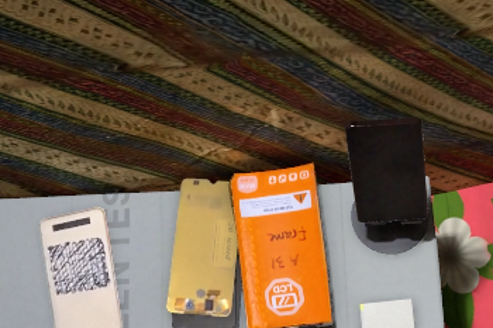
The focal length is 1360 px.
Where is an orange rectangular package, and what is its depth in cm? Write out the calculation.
Location: (276, 290)
Endpoints: (239, 255), (325, 243)
Apparent span = √((325 − 239)² + (255 − 243)²) = 87 px
Actual span ≈ 8.8 cm
Distance = focal length × actual span / apparent span = 1360 × 8.8 / 87 = 137.6 cm
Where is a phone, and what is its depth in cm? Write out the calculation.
Location: (395, 175)
Endpoints: (351, 172), (425, 167)
Apparent span = √((425 − 351)² + (172 − 167)²) = 74 px
Actual span ≈ 7.2 cm
Distance = focal length × actual span / apparent span = 1360 × 7.2 / 74 = 132.3 cm
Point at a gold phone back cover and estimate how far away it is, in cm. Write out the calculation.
Location: (73, 296)
Endpoints: (46, 280), (113, 270)
Apparent span = √((113 − 46)² + (280 − 270)²) = 68 px
Actual span ≈ 7.0 cm
Distance = focal length × actual span / apparent span = 1360 × 7.0 / 68 = 140.0 cm
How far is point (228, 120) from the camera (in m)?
1.318
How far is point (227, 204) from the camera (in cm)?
143.1
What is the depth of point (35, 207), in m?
1.441
